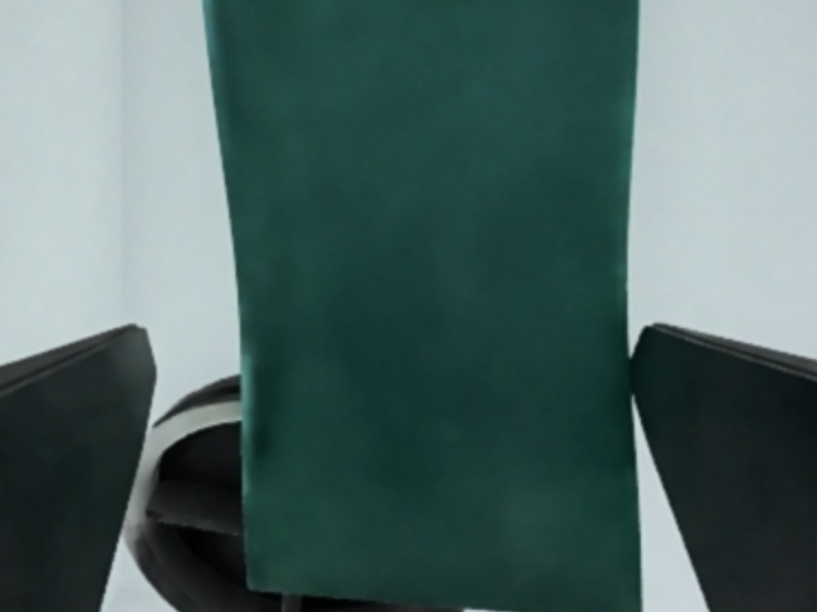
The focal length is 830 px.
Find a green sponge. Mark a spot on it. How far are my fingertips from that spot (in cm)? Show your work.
Where the fingertips would meet: pixel (393, 346), depth ≈ 12.6 cm
Green sponge: pixel (483, 309), depth ≈ 13.2 cm
Forward = object depth − fingertip depth = 13.2 − 12.6 = 0.6 cm
Right of the fingertips ≈ 1.5 cm
Down from the fingertips ≈ -0.5 cm
Total distance = √(forward² + right² + down²) = √(0.6² + 1.5² + (-0.5)²) = 1.7 cm
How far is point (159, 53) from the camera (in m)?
0.166
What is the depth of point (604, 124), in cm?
12.3
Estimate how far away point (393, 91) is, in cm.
13.1
